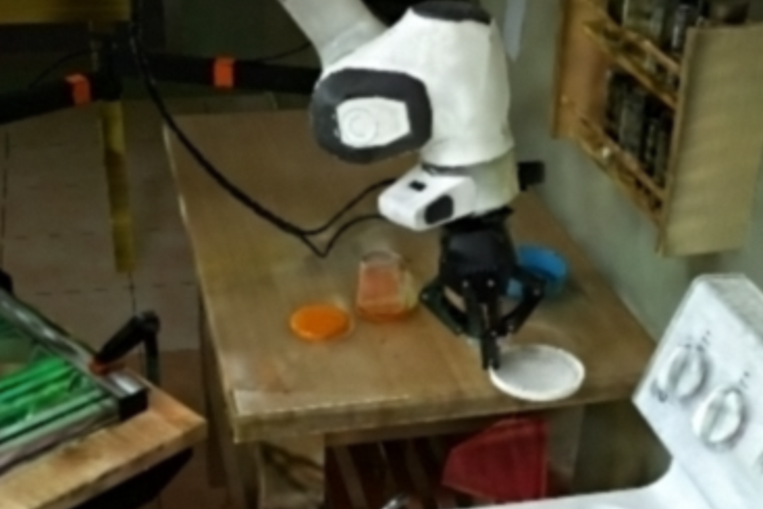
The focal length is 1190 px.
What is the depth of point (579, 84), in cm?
149.4
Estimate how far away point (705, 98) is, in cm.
116.4
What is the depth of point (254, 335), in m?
1.447
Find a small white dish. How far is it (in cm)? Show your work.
Position in the image: (541, 381)
Edges: (490, 372), (584, 372)
Size in pixels = 584 − 490 = 94 px
Actual size ≈ 9.5 cm
Depth = focal length × actual size / size in pixels = 1190 × 9.5 / 94 = 120.3 cm
